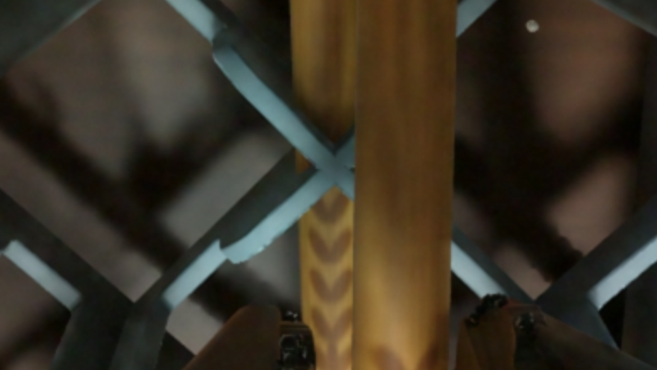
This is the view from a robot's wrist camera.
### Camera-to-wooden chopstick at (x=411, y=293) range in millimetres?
82

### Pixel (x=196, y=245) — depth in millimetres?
133

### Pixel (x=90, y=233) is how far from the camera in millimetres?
146

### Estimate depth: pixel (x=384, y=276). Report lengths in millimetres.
82

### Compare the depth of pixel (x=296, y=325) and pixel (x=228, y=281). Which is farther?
pixel (x=228, y=281)

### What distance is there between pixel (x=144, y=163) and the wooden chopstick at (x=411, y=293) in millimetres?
69

